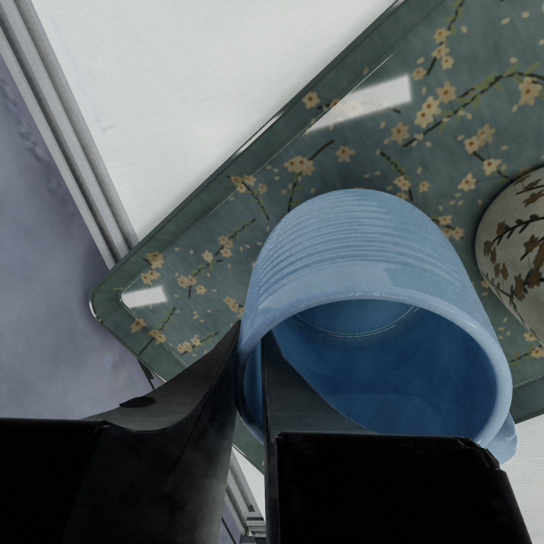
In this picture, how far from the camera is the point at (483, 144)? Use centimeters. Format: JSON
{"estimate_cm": 21.9}
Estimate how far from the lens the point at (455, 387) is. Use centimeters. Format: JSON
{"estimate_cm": 13.7}
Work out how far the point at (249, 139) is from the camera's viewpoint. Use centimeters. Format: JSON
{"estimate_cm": 22.1}
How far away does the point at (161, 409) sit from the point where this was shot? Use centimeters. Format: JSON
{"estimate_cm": 6.7}
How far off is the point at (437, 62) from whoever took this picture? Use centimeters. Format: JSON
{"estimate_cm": 20.5}
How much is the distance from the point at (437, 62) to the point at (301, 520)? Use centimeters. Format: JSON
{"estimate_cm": 24.8}
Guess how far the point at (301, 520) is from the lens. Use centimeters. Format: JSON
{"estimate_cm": 2.7}
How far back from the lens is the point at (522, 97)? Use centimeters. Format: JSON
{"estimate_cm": 20.6}
